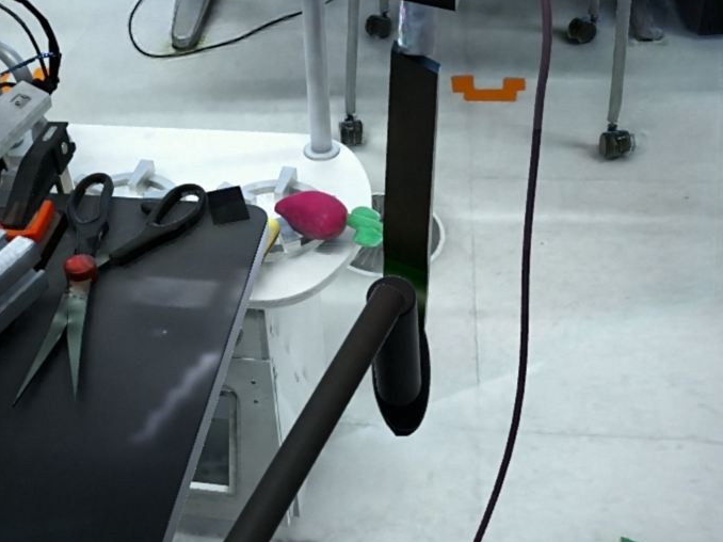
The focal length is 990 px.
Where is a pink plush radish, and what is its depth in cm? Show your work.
Location: (301, 217)
Edges: (326, 240), (332, 195)
Apparent size = √((332 - 326)² + (240 - 195)²) = 45 px
Physical size ≈ 4.7 cm
Distance from the camera = focal length · physical size / apparent size = 990 · 4.7 / 45 = 103.4 cm
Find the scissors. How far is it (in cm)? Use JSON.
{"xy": [75, 303], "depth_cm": 61.2}
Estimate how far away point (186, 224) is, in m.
0.67
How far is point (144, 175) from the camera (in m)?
1.14
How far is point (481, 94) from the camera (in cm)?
210.8
